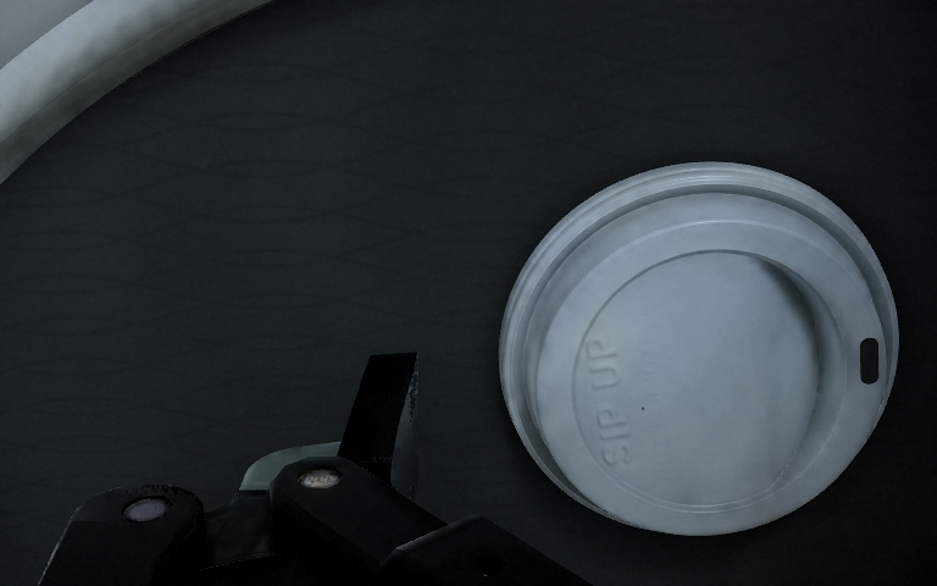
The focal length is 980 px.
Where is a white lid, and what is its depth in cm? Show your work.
Position in the image: (700, 358)
Endpoints: (499, 349), (897, 349)
Apparent size = 897 - 499 = 398 px
Physical size ~ 8.6 cm
Depth = focal length * physical size / apparent size = 980 * 8.6 / 398 = 21.2 cm
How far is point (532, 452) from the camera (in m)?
0.23
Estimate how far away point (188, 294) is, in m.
0.23
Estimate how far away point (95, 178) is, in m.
0.22
